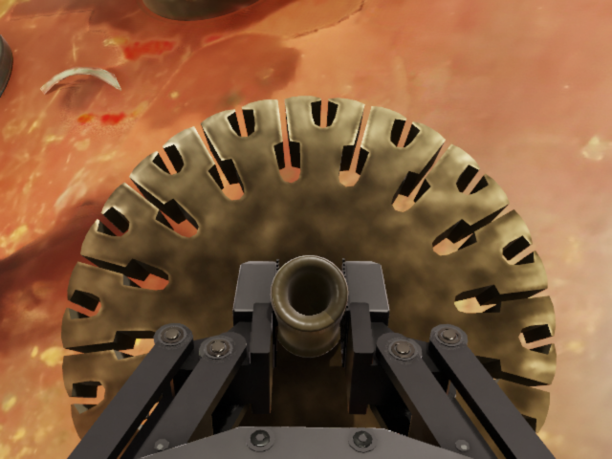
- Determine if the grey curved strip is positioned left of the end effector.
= Yes
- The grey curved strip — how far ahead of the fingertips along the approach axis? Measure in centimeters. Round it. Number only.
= 29
